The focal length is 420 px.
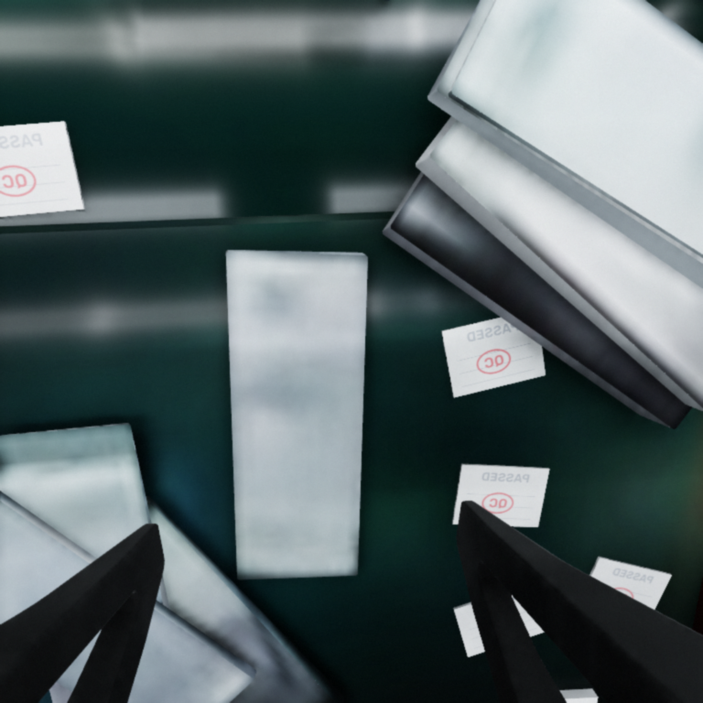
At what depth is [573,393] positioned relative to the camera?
8.10 inches

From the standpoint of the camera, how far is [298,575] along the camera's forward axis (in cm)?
20.7

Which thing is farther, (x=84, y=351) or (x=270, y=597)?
(x=270, y=597)

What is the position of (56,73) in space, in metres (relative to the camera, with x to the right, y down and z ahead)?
(-0.115, -0.108, 0.161)

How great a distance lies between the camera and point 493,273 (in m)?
0.17

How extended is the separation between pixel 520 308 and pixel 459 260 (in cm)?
3.3

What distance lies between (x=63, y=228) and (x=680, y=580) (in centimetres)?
35.9

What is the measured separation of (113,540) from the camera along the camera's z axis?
7.43 inches

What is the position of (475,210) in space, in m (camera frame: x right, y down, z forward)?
(0.047, -0.053, 0.156)

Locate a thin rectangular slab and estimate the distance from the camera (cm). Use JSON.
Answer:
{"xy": [289, 311], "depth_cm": 18.1}

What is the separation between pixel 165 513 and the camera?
19.6 centimetres

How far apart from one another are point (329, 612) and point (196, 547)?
0.08 m

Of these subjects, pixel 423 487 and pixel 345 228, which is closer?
pixel 345 228

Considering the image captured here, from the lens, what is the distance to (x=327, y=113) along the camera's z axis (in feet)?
0.56

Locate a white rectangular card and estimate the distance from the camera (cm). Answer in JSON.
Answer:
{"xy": [473, 362], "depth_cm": 19.6}

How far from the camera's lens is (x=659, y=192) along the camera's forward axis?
0.481 feet

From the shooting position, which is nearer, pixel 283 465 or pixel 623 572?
pixel 283 465

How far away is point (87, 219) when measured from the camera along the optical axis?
17.3 centimetres
